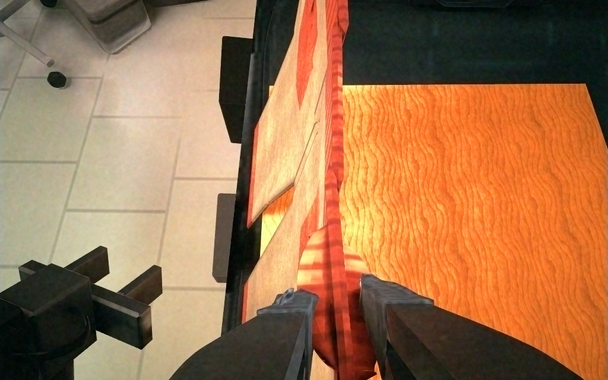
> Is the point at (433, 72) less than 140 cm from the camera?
yes
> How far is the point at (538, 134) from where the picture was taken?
~48.3 cm
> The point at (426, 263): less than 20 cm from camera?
no
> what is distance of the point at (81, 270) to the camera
~31.8 cm
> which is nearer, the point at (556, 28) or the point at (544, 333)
the point at (544, 333)
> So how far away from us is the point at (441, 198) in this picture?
~45.2 cm
